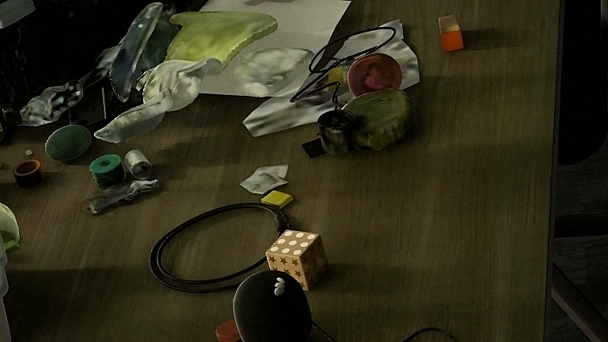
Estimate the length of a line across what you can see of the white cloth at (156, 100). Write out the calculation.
True span ≈ 17.8 cm
Edge pixels: (114, 142), (198, 61)
Apparent span = √((198 − 114)² + (142 − 61)²) = 117 px
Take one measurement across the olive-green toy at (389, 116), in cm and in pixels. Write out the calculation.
True span ≈ 9.3 cm
Edge pixels: (355, 127), (414, 109)
Apparent span = √((414 − 355)² + (127 − 109)²) = 62 px
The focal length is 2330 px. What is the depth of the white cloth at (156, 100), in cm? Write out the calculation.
Depth = focal length × true span / apparent span = 2330 × 17.8 / 117 = 354.5 cm
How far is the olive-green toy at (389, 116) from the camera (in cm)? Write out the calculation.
Depth = focal length × true span / apparent span = 2330 × 9.3 / 62 = 349.5 cm
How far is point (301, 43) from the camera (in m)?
3.700
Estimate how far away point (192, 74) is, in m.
3.533
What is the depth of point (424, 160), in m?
3.357
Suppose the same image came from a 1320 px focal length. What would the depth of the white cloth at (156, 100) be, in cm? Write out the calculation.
Depth = focal length × true span / apparent span = 1320 × 17.8 / 117 = 200.8 cm
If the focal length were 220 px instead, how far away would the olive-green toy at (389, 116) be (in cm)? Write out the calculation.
Depth = focal length × true span / apparent span = 220 × 9.3 / 62 = 33.0 cm
